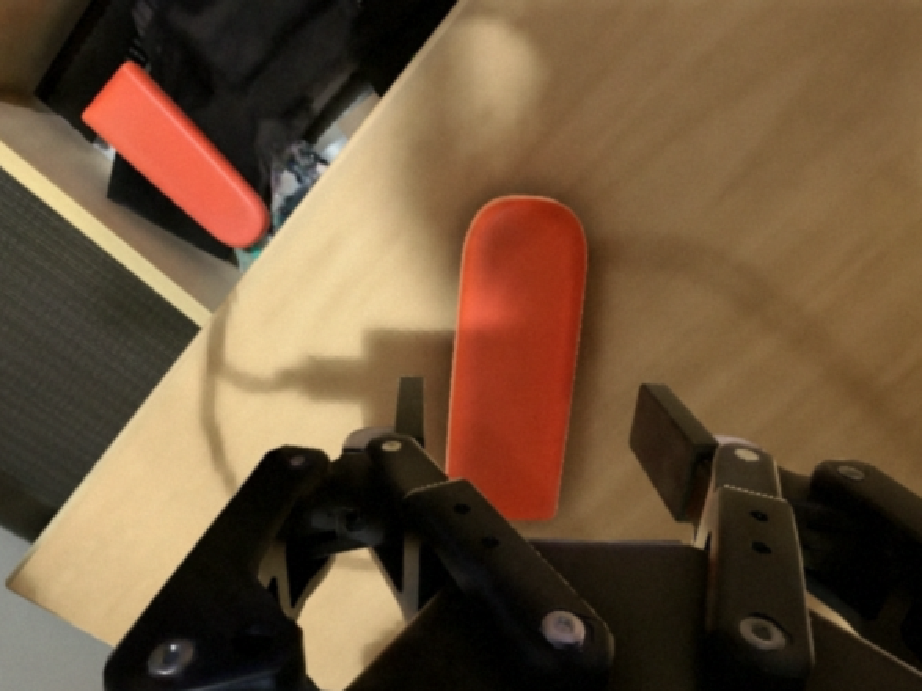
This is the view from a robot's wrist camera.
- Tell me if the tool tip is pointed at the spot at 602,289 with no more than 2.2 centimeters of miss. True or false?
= False.
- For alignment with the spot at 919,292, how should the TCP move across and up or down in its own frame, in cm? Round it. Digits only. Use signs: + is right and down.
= 15, -2
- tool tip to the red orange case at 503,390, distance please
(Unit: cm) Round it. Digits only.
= 2
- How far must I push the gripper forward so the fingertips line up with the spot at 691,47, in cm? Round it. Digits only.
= 4
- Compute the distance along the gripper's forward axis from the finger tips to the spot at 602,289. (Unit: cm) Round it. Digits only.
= 4
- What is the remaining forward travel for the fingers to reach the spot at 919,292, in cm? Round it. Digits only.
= 4
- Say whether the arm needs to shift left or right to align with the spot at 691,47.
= right
